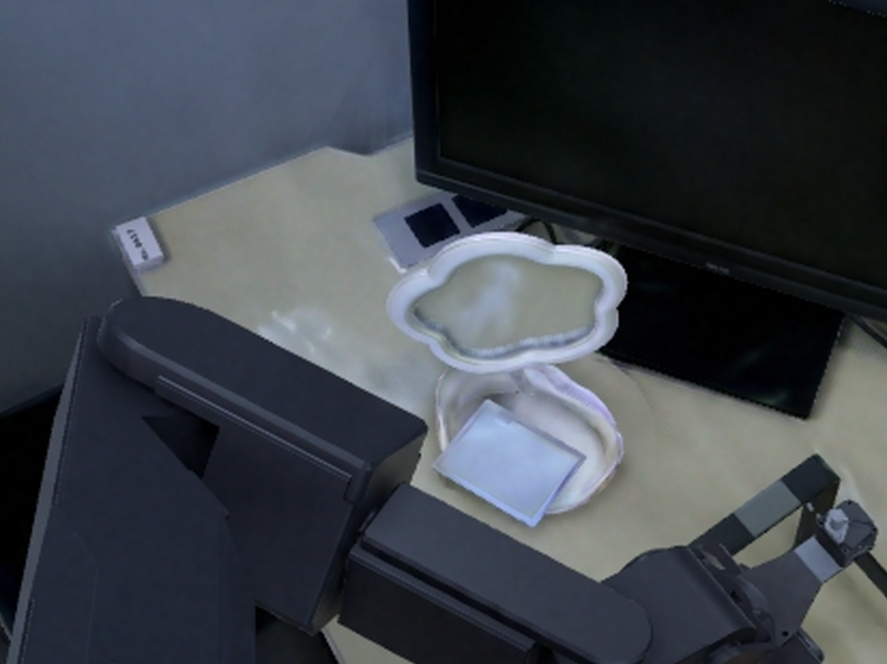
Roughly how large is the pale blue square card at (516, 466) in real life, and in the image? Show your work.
Actual size ≈ 9.4 cm
Opposite edges: (458, 432), (560, 492)
Size in pixels = √((560 - 458)² + (492 - 432)²) = 118 px
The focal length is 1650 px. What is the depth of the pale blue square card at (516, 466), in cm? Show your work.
Depth = focal length · actual size / size in pixels = 1650 · 9.4 / 118 = 131.4 cm
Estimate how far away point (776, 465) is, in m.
1.30
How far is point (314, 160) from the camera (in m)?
1.45
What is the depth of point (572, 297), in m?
1.12
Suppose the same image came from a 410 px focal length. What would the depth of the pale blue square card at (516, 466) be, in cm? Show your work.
Depth = focal length · actual size / size in pixels = 410 · 9.4 / 118 = 32.7 cm
